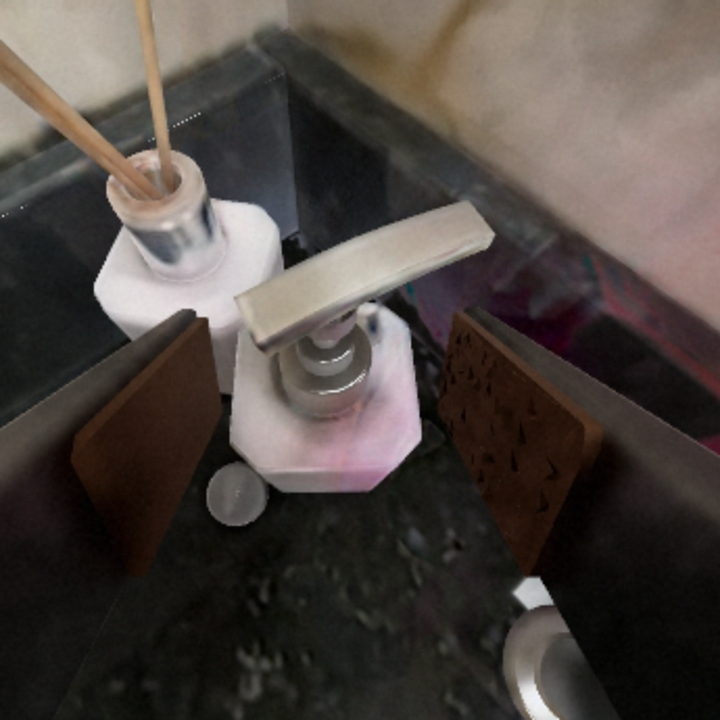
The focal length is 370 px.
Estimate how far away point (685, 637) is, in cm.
3.1
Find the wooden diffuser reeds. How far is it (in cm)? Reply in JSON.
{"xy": [155, 94], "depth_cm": 9.5}
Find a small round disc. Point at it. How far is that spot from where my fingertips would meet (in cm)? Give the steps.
Where the fingertips would meet: at (329, 364), depth ~ 8.8 cm
Small round disc: at (238, 499), depth ~ 16.4 cm
Ahead = object depth - fingertip depth = 16.4 - 8.8 = 7.6 cm
Right of the fingertips ~ -3.9 cm
Down from the fingertips ~ 5.2 cm
Total distance = sqrt(ahead**2 + right**2 + down**2) = sqrt(7.6**2 + (-3.9)**2 + 5.2**2) = 10.0 cm
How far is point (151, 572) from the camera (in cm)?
16.2
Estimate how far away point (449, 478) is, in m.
0.17
